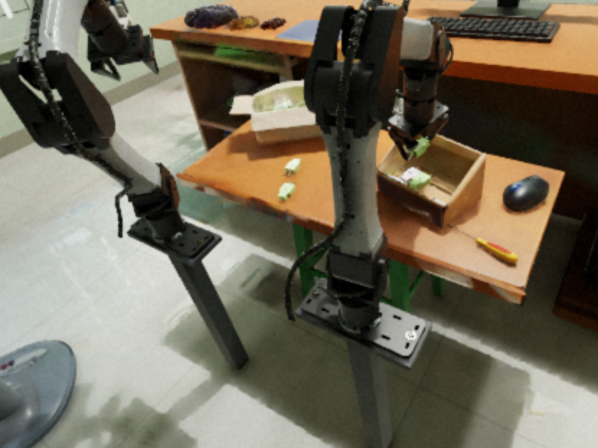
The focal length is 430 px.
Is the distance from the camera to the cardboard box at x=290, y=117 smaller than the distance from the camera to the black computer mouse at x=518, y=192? no
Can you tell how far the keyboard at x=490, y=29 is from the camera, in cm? around 104.2 cm
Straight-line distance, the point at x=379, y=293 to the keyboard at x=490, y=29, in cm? around 81.8 cm
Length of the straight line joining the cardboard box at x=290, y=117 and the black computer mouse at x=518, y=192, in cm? around 57.0 cm
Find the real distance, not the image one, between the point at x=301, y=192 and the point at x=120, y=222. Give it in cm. around 39.2 cm
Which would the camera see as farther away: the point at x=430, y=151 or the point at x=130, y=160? the point at x=430, y=151
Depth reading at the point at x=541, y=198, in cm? around 82.0 cm
